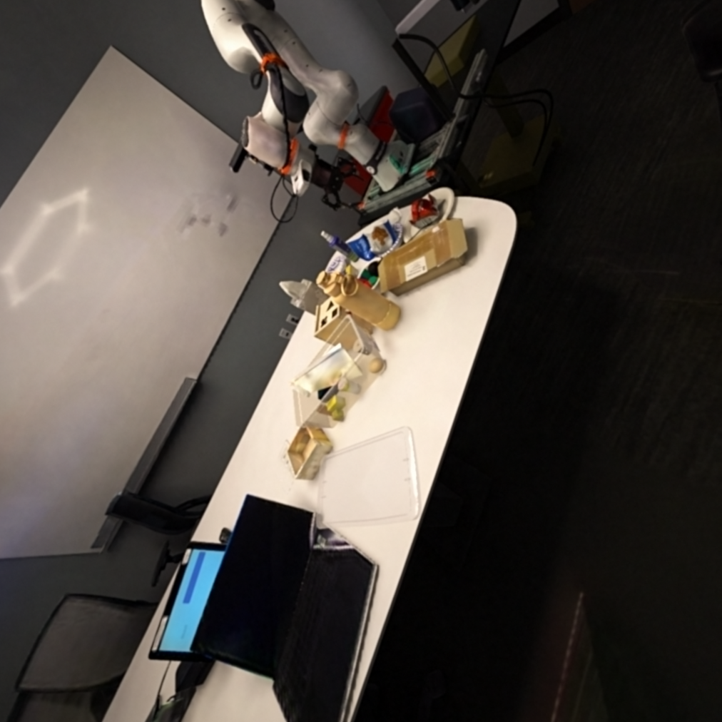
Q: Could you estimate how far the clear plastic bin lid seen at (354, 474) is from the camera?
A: 768 millimetres.
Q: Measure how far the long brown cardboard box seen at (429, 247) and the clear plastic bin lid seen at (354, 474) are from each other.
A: 645 millimetres.
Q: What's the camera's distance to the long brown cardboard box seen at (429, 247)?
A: 730 millimetres.
